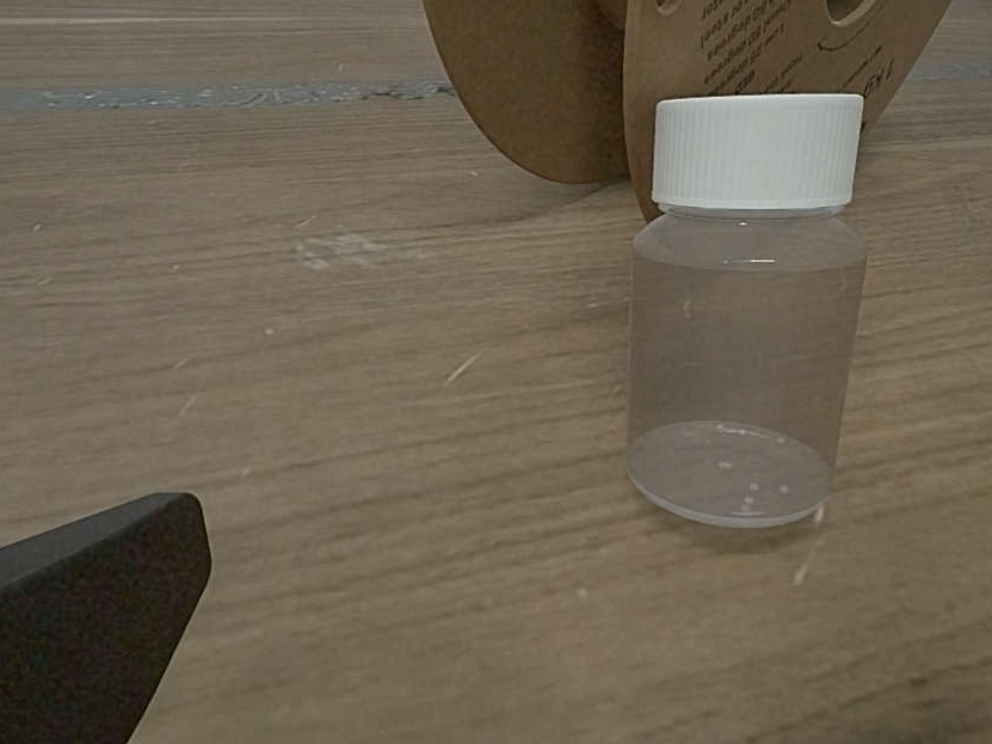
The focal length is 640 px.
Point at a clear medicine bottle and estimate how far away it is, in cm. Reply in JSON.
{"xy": [708, 332], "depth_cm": 11.4}
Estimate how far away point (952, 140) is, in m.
0.301
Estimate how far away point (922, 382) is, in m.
0.185
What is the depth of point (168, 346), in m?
0.174
